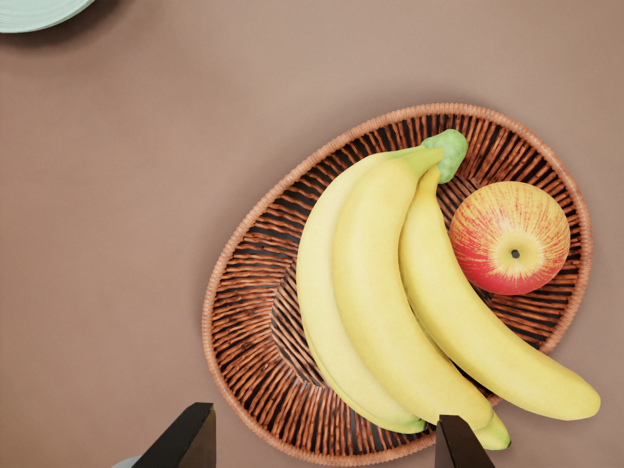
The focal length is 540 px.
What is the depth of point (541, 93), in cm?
38.0
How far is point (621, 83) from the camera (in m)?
0.374
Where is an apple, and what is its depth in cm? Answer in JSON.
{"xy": [535, 229], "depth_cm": 31.7}
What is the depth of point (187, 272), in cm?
42.2
